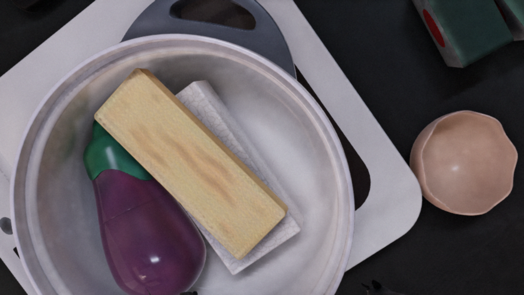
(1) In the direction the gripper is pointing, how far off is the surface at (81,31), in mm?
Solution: Approximately 132 mm.
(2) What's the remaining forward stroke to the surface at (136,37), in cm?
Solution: The surface at (136,37) is 7.9 cm ahead.
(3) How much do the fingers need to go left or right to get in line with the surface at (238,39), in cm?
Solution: It's 1.3 cm left.
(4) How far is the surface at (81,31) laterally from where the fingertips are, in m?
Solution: That's 0.081 m left.
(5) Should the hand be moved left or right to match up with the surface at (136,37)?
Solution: Left, judging by the image.
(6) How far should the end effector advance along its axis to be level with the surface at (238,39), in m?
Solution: 0.075 m from the fingertips.
